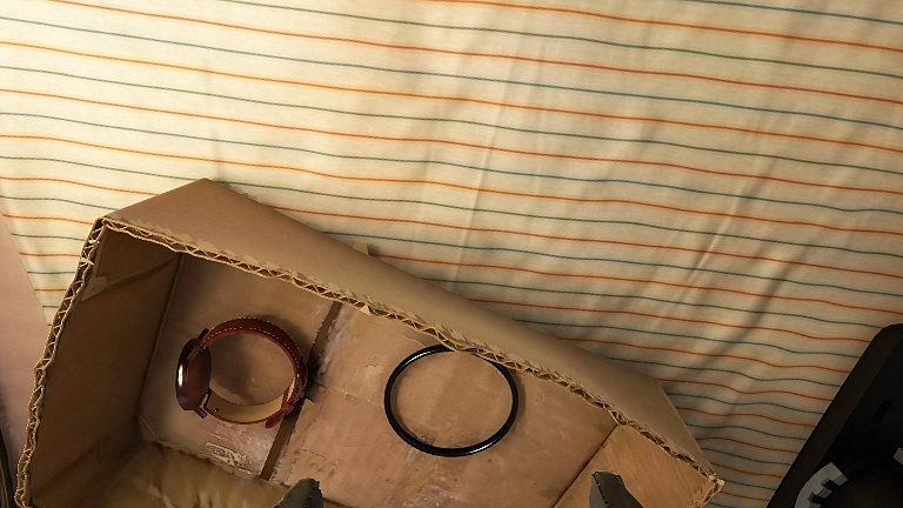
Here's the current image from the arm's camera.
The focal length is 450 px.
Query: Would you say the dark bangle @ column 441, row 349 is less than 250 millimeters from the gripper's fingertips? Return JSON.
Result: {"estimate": true}
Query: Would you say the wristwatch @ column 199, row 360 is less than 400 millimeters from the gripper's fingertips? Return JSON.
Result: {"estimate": true}
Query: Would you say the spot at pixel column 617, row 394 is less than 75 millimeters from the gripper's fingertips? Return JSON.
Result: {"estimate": false}
